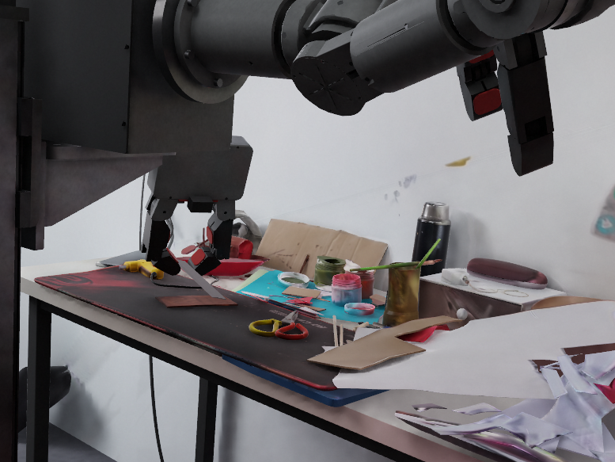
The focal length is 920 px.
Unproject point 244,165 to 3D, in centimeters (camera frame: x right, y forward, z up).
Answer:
(-11.5, 169.2, 12.1)

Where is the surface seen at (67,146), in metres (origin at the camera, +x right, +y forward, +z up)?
(-0.285, 1.089, 0.100)

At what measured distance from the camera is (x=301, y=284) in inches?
75.87

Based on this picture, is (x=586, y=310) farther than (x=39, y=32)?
Yes

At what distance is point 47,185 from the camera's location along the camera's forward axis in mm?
1089

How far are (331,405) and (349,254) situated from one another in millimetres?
758

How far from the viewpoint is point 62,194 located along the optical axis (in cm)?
110.8

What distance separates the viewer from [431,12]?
2.449 ft

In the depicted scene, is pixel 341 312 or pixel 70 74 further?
pixel 341 312

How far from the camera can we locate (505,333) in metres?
1.471

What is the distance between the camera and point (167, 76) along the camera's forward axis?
104.2cm

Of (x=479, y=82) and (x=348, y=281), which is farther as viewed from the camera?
(x=348, y=281)

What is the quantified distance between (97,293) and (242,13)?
888 millimetres

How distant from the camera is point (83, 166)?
112.6 cm

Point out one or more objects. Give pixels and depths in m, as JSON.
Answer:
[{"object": "scissors", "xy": [298, 337], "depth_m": 1.538}, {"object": "brown cardboard cutout", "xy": [371, 351], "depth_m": 1.415}, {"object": "pink paint jar", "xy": [352, 291], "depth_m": 1.810}, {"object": "white paper sheet", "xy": [505, 345], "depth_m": 1.411}]

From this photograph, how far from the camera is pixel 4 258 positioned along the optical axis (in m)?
1.050

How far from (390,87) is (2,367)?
57.1 cm

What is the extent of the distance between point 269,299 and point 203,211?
9.48 inches
